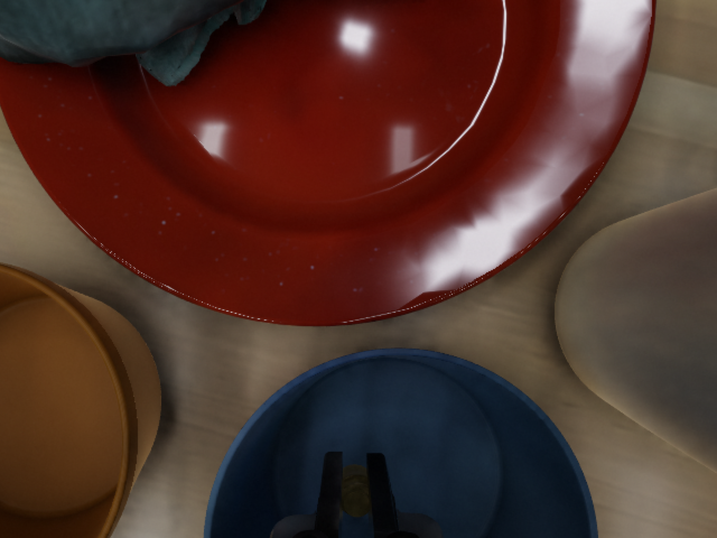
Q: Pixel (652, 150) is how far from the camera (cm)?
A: ~17.8 centimetres
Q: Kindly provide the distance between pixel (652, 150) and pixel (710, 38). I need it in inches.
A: ~2.2 inches
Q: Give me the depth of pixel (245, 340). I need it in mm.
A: ~176 millimetres
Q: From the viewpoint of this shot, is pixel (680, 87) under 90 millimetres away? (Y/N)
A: N
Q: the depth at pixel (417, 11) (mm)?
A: ~175 millimetres
